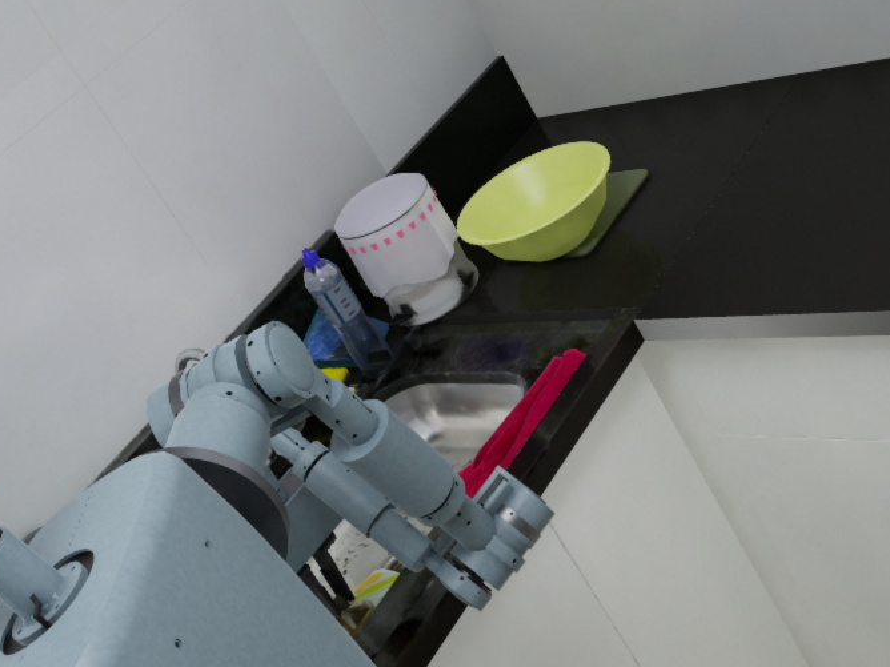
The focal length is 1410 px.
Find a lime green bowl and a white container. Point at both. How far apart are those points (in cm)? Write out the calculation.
Lime green bowl: pixel (569, 203), depth: about 236.7 cm
White container: pixel (403, 225), depth: about 225.4 cm
Offset across the image: about 28.0 cm
Depth offset = 236.7 - 225.4 = 11.3 cm
Total distance = sqrt(offset across the image^2 + depth offset^2) = sqrt(28.0^2 + 11.3^2) = 30.2 cm
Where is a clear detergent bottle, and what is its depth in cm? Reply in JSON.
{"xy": [361, 329], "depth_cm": 227.2}
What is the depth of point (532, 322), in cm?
220.0
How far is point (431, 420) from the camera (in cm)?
227.3
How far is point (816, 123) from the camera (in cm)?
223.6
